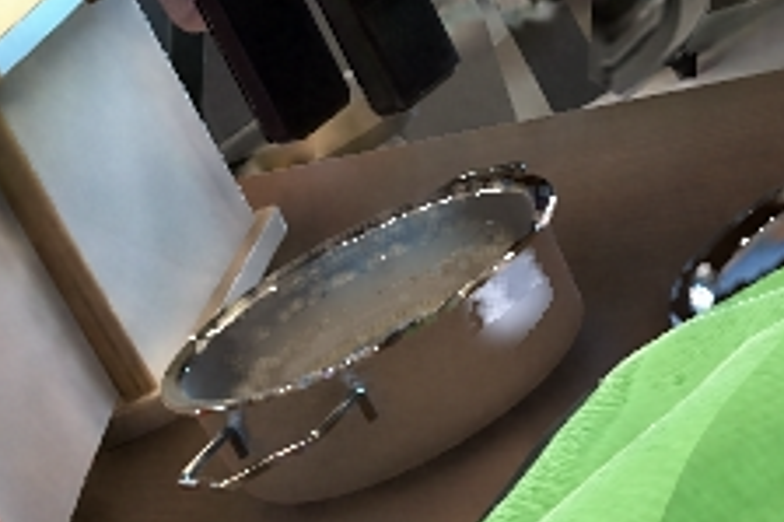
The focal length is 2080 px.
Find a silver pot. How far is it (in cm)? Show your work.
Pixel: (495, 313)
Edge pixels: (208, 434), (563, 256)
Span in pixels = √((563 - 208)² + (434 - 256)²) = 397 px
Actual span ≈ 8.5 cm
Distance from the camera = focal length × actual span / span in pixels = 2080 × 8.5 / 397 = 44.5 cm
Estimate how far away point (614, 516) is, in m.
0.246
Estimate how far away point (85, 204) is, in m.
0.553
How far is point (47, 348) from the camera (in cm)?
52.2
